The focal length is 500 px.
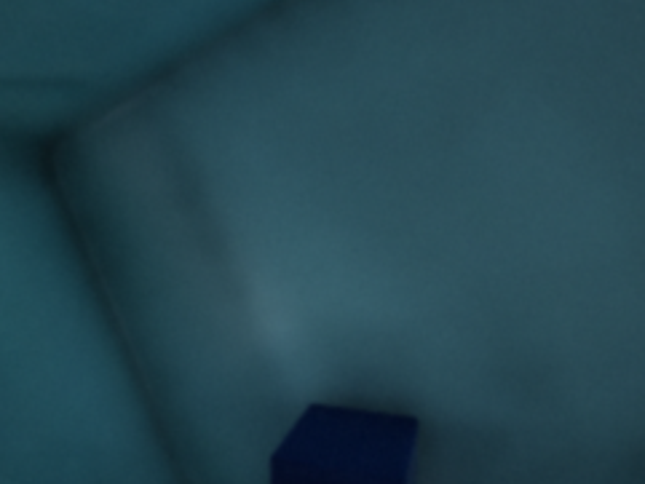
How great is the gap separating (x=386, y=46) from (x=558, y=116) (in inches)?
1.81

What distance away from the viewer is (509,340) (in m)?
0.132

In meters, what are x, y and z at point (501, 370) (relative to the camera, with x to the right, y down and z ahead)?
(0.049, 0.036, 0.133)

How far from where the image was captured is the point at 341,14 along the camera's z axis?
5.34 inches

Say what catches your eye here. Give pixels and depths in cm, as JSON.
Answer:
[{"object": "blue cube", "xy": [359, 463], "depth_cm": 11.5}]

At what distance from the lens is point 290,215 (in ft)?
0.479

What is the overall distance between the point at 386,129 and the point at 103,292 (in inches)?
4.26

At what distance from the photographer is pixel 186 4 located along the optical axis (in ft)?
0.414

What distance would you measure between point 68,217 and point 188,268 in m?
0.047

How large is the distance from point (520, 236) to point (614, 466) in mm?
67

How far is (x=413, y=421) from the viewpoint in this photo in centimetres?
13.8

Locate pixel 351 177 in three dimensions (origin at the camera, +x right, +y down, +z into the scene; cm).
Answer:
(0.8, -1.7, 13.9)

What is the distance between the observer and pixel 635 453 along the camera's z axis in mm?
126

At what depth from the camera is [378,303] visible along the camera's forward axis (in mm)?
141

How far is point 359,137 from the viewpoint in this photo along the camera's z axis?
138 millimetres
